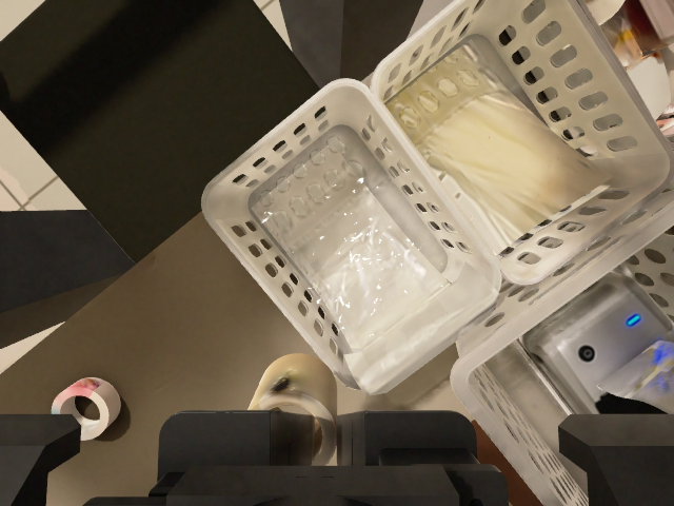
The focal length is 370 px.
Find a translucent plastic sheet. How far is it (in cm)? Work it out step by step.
Position in the image: (420, 298)
Edges: (357, 340), (428, 288)
Apparent span = √((428 - 357)² + (340 - 288)²) = 88 px
True span ≈ 6.0 cm
Distance from the camera = focal length × true span / apparent span = 370 × 6.0 / 88 = 25.2 cm
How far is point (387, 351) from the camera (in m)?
0.236
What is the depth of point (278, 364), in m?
0.179
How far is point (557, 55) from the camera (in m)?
0.247
